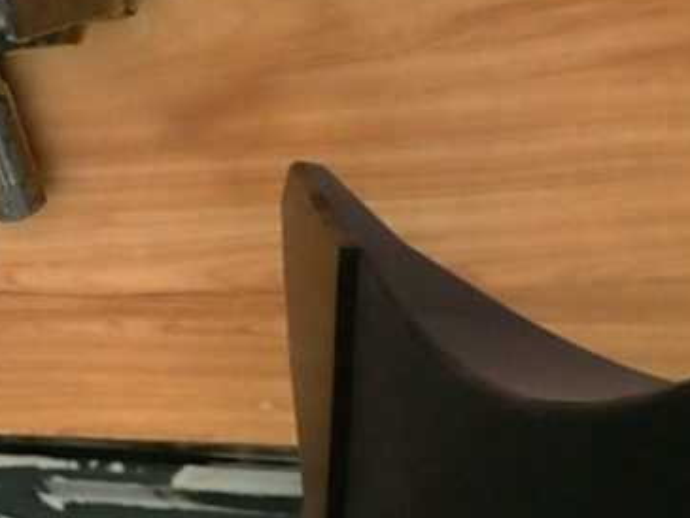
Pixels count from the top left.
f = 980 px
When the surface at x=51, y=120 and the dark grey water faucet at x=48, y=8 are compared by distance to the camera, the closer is the dark grey water faucet at x=48, y=8.
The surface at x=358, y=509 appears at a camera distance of 0.110 m.
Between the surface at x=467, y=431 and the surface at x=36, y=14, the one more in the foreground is the surface at x=467, y=431.
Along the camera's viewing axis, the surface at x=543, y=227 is 0.327 m out.
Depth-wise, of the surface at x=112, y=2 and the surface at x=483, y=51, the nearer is the surface at x=112, y=2.
